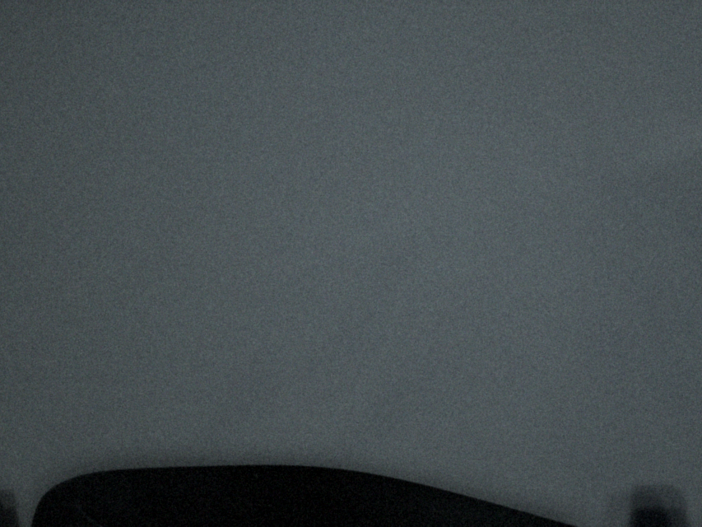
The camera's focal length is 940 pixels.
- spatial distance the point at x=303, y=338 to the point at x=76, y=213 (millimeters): 34
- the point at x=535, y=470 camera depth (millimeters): 123
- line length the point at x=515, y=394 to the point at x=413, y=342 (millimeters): 15
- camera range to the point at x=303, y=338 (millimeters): 123
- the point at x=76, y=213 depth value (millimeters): 123
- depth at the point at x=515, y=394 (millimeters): 124
